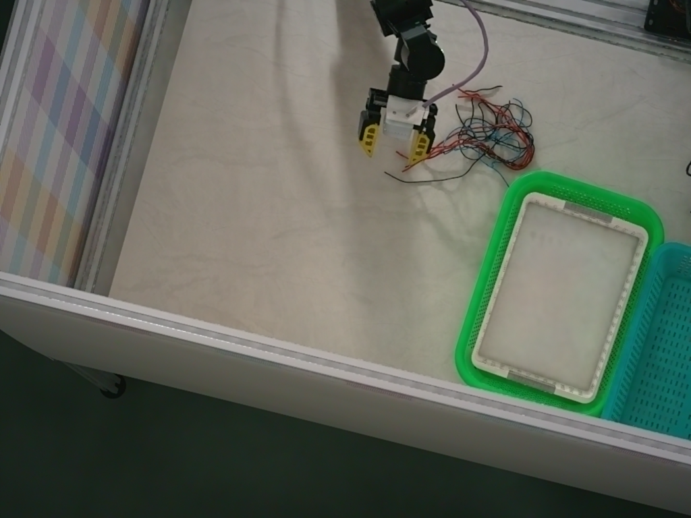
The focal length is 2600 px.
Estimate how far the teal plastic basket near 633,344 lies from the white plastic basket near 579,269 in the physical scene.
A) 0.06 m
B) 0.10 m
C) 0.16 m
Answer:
C
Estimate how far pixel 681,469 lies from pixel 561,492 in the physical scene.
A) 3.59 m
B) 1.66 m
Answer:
B
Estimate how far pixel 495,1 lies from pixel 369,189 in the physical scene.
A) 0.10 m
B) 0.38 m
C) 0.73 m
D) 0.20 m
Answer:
B
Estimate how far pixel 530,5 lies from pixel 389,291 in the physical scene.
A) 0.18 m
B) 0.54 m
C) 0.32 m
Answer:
B
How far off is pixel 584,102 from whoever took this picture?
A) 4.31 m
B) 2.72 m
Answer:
A
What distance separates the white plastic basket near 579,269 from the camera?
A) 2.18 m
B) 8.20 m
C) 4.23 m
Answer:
C
